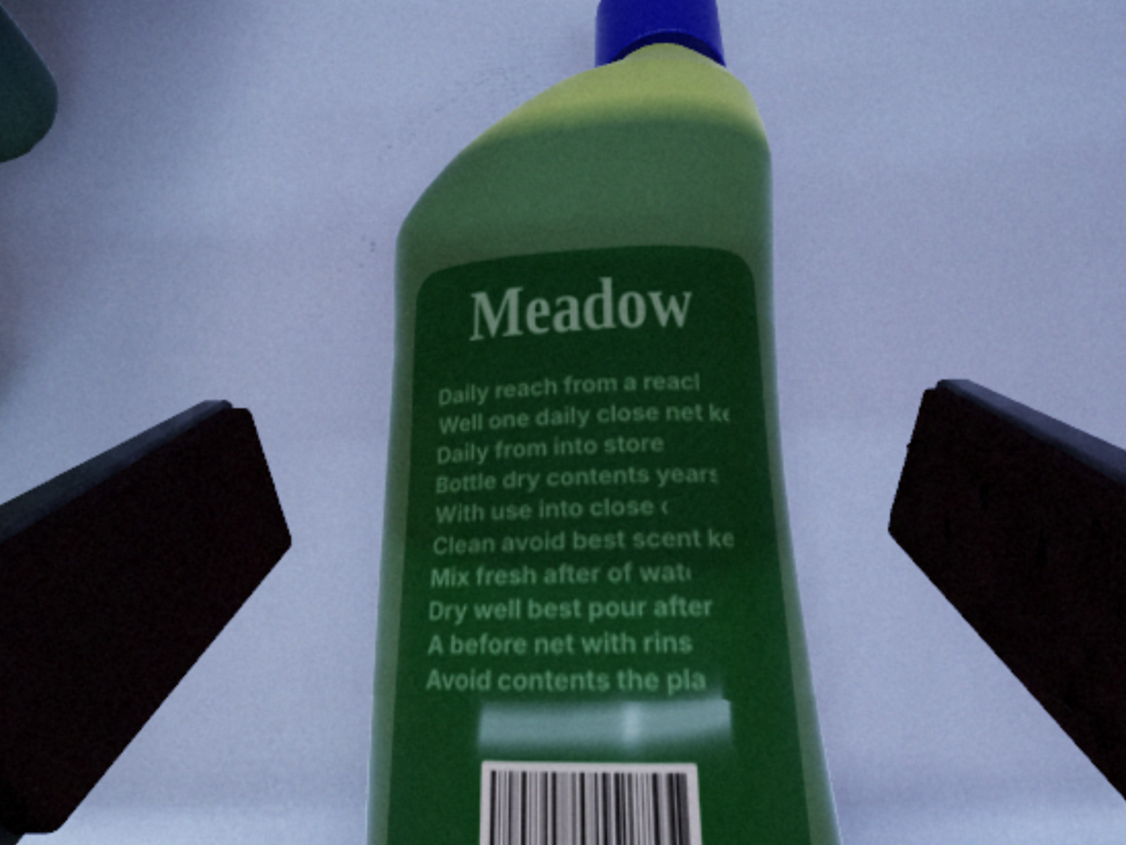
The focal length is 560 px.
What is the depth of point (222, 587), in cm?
6.6
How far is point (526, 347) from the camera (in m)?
0.100
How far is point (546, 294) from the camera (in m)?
0.101
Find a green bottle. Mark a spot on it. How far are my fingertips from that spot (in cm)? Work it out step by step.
Where the fingertips would meet: at (580, 471), depth ≈ 7.6 cm
Green bottle: at (622, 210), depth ≈ 10.3 cm
Forward = object depth - fingertip depth = 10.3 - 7.6 = 2.7 cm
Right of the fingertips ≈ 0.8 cm
Down from the fingertips ≈ -4.9 cm
Straight-line distance = √(forward² + right² + down²) = √(2.7² + 0.8² + (-4.9)²) = 5.7 cm
